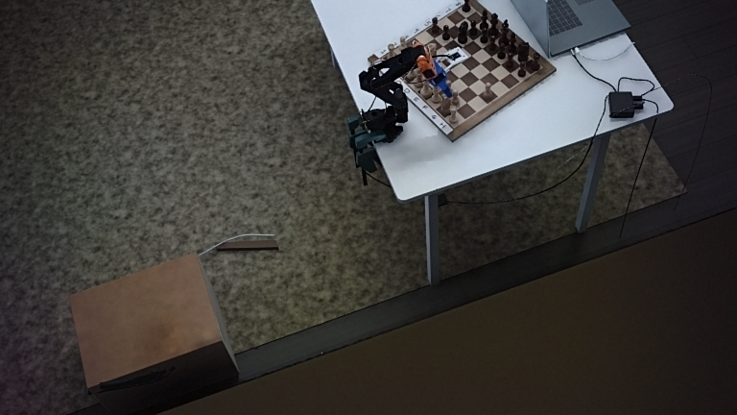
| distance the spot at pixel (478,63) to the usb hub at (627,97) | 0.4m |
| the usb hub at (627,97) camera distance | 2.5m |
| direct distance the spot at pixel (440,253)–the spot at pixel (350,214) | 0.4m |
| depth at the spot at pixel (478,63) | 2.6m |
| the spot at pixel (664,142)–the spot at pixel (97,339) distance | 2.0m |
